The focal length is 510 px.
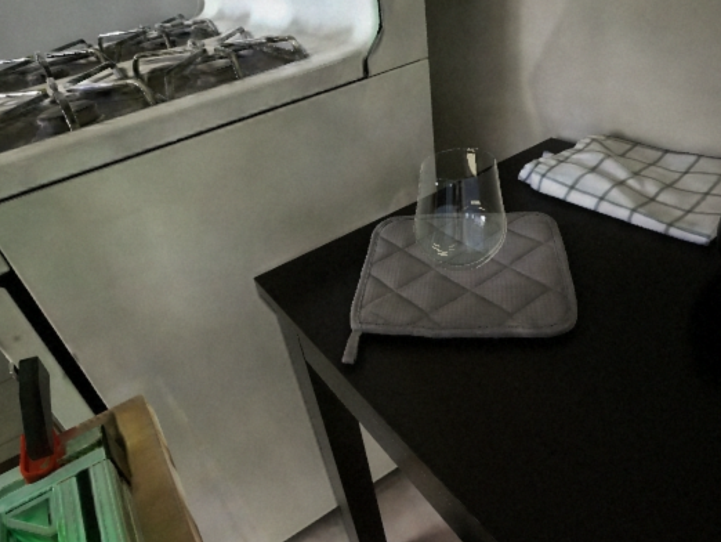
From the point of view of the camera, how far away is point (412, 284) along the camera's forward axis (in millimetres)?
518

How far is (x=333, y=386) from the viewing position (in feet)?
1.774

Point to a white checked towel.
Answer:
(660, 202)

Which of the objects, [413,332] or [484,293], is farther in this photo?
[484,293]

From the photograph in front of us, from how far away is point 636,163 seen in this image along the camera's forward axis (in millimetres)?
633

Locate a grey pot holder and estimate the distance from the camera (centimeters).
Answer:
(507, 293), 48.2 centimeters

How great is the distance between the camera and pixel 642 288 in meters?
0.480

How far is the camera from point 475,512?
0.328 metres

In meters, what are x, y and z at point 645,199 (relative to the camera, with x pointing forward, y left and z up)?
(0.577, -0.316, 0.078)

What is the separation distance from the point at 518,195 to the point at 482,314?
248 millimetres

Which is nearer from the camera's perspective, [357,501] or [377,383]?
[377,383]

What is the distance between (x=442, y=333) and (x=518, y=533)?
0.178m

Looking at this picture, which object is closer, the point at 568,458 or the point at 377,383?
the point at 568,458

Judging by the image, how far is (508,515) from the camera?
32.4cm

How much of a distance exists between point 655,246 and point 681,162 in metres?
0.163

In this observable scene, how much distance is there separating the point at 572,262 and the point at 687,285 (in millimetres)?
100

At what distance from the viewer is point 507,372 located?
42.0 cm

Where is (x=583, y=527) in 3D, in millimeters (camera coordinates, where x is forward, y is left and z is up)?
(312, -137, -158)

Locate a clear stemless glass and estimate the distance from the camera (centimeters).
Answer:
(449, 205), 46.4 centimeters

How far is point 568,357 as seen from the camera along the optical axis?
42.4 cm
